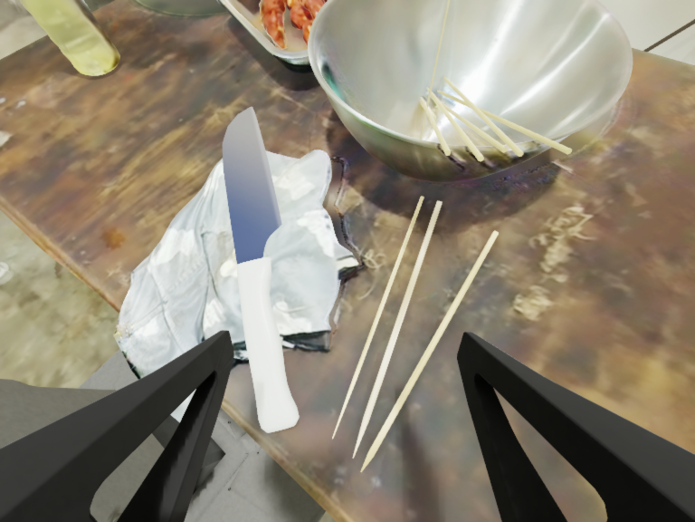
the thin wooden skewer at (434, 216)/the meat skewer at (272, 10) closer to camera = thin wooden skewer
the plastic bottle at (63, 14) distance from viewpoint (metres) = 0.33
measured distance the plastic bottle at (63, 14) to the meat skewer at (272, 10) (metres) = 0.24
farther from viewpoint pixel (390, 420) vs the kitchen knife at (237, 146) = kitchen knife at (237, 146)
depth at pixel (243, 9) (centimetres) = 42
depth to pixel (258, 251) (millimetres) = 225
